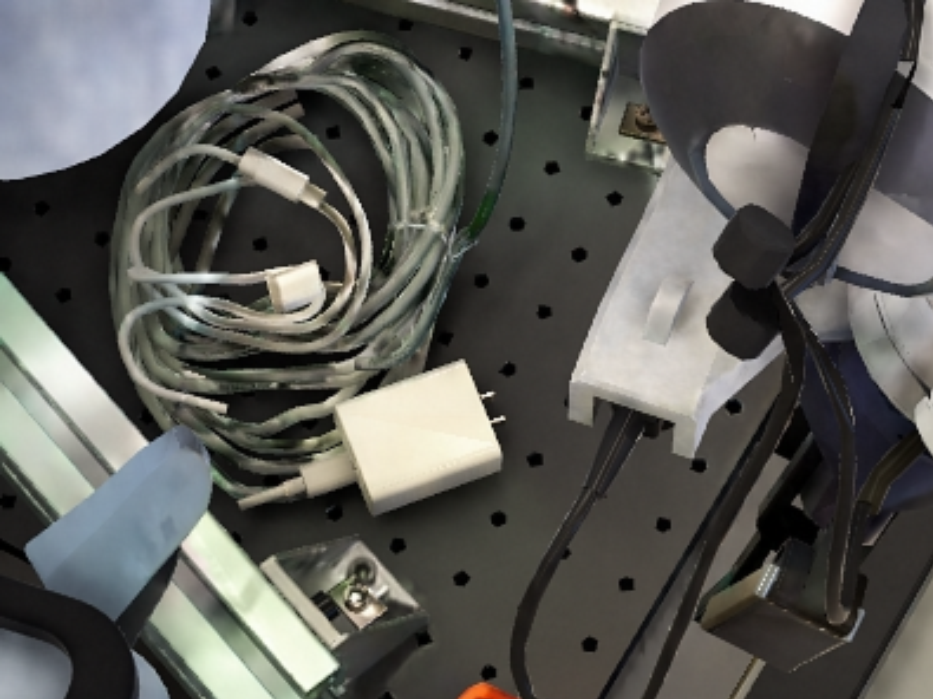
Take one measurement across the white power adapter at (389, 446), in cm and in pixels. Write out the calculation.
True size ≈ 9.0 cm
Endpoints: (238, 502), (486, 412)
Size in the image = sqrt((486 - 238)^2 + (502 - 412)^2) = 264 px
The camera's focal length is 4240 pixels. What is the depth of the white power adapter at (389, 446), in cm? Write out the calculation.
Distance from the camera = focal length * true size / size in the image = 4240 * 9.0 / 264 = 144.5 cm
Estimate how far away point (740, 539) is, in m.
1.47
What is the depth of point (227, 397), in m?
1.48
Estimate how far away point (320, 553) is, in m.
1.43
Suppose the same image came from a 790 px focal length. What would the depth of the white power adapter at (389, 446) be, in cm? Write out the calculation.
Distance from the camera = focal length * true size / size in the image = 790 * 9.0 / 264 = 26.9 cm
